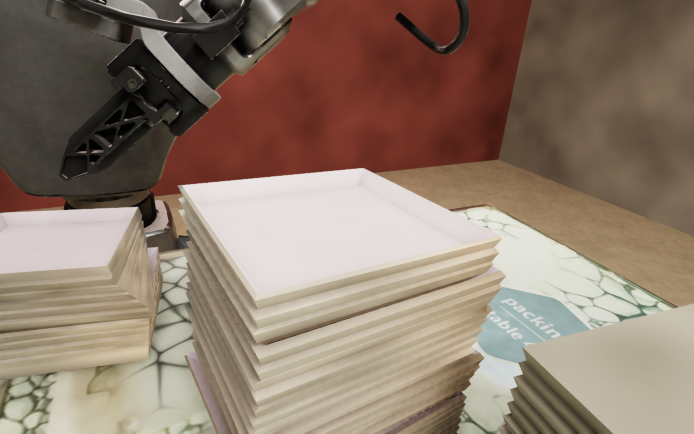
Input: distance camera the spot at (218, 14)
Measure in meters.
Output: roughly 0.264 metres
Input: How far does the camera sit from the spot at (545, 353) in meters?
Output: roughly 0.143 metres
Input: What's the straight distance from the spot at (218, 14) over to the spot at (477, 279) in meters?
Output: roughly 0.220 metres
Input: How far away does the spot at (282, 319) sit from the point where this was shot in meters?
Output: roughly 0.138 metres
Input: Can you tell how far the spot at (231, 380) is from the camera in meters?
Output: roughly 0.167 metres
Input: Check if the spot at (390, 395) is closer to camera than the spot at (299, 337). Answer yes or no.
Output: no
